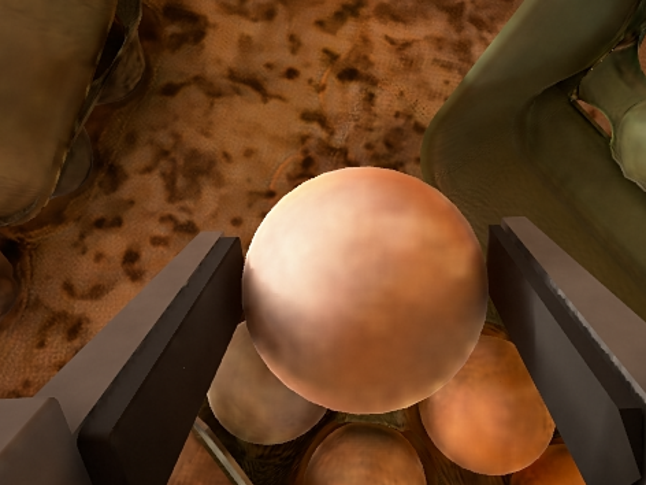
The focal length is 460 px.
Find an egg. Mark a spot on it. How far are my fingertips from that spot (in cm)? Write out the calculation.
Where the fingertips would meet: at (365, 260), depth ≈ 8.2 cm
Egg: at (363, 269), depth ≈ 6.0 cm
Forward = object depth − fingertip depth = 6.0 − 8.2 = -2.2 cm
Right of the fingertips ≈ 0.0 cm
Down from the fingertips ≈ 0.0 cm
Straight-line distance = √(forward² + right² + down²) = √((-2.2)² + 0.0² + 0.0²) = 2.2 cm
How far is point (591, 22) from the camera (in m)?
0.122
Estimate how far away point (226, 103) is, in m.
0.202
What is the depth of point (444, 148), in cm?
15.3
